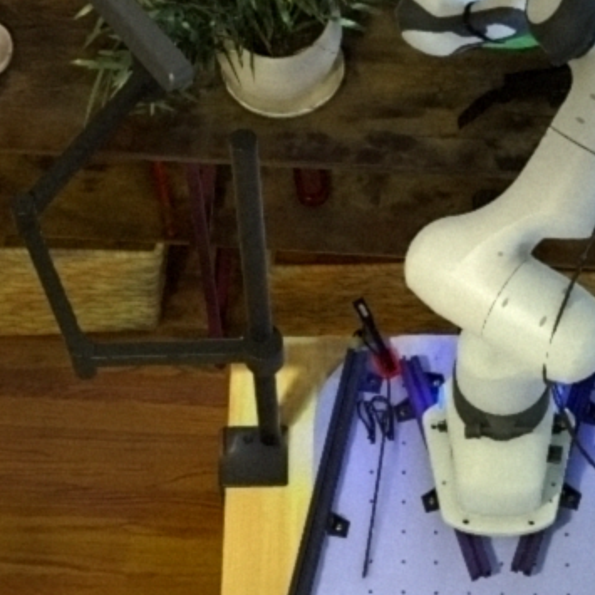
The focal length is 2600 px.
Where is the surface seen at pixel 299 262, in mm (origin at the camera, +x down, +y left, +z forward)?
(-58, -3, 4307)

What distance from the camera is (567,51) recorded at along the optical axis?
2.907 meters

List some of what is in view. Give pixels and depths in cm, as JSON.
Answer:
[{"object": "green potted plant", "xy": [289, 47], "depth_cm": 354.7}]

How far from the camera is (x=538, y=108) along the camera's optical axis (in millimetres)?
3659

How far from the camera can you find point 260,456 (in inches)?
129.18

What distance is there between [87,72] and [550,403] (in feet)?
3.042

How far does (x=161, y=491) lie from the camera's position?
4248 mm

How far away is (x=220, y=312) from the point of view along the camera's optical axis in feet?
14.042

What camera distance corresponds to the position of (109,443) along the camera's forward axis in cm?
429.0

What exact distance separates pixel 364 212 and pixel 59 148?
1.725 ft

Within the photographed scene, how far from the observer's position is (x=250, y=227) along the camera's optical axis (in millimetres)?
2781

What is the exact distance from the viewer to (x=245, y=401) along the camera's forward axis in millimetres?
3325

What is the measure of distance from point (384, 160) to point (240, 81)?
23.0 cm

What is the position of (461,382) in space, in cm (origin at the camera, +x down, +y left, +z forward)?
(10.2, -19.5, 309.7)

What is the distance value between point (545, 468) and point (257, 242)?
23.28 inches
